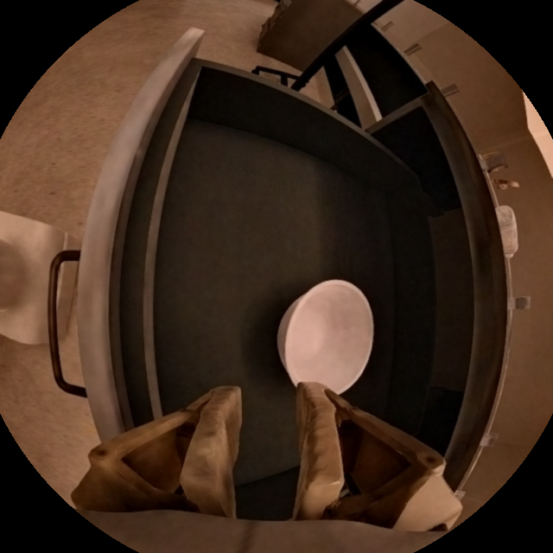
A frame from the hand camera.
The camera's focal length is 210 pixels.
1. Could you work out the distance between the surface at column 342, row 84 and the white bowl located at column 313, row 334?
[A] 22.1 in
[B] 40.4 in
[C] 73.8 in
C
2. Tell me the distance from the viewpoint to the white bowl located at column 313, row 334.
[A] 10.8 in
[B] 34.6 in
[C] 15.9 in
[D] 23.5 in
A
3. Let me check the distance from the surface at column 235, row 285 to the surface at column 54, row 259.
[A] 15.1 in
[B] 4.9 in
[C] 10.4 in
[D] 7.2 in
D
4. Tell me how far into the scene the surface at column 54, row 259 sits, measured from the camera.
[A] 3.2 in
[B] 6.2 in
A
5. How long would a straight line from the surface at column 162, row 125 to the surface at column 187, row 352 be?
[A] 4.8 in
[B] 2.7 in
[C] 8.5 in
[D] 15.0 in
C
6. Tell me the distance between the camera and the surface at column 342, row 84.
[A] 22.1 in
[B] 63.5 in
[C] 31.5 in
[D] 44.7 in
D
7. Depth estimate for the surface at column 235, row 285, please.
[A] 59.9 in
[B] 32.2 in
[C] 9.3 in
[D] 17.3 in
C
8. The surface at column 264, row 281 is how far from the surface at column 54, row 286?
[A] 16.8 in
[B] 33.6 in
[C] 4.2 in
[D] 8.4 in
D
